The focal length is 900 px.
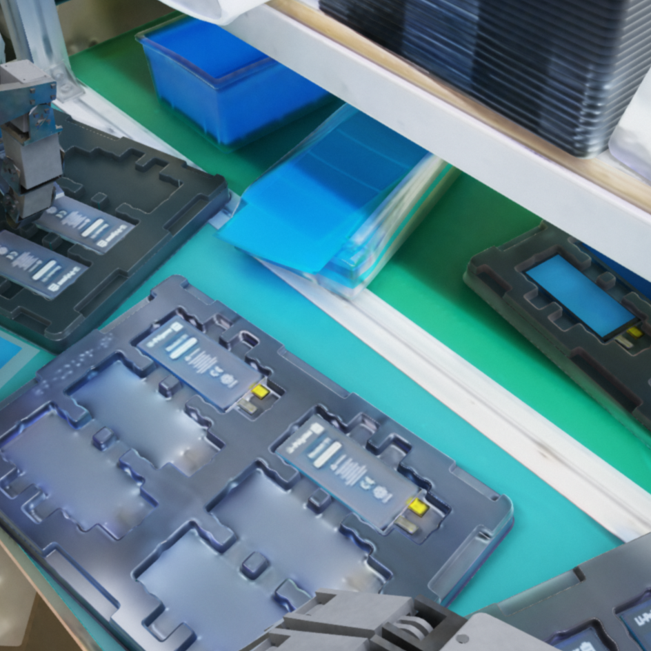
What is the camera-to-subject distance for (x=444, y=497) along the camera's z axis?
0.602 meters

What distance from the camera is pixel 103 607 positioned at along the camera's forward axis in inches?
22.00

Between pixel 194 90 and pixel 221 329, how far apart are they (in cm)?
29.3

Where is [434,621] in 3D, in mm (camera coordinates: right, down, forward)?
(46, 126, 384)

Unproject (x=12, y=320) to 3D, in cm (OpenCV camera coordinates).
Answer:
(-25.0, -0.4, 71.8)

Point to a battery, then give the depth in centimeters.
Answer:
[372, 487], 61.2 centimeters

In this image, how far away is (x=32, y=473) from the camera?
24.65 inches

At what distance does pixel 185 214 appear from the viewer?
803 millimetres

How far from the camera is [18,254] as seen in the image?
76.4 cm

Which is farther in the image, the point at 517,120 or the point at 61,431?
the point at 61,431

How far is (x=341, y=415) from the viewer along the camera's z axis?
648 millimetres

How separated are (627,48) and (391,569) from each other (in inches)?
13.19

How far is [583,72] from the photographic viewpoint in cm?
47.3

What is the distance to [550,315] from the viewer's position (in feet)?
2.386

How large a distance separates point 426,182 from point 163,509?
380mm

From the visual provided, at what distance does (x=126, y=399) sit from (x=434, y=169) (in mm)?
345

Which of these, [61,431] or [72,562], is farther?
[61,431]

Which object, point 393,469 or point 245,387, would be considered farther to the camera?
point 245,387
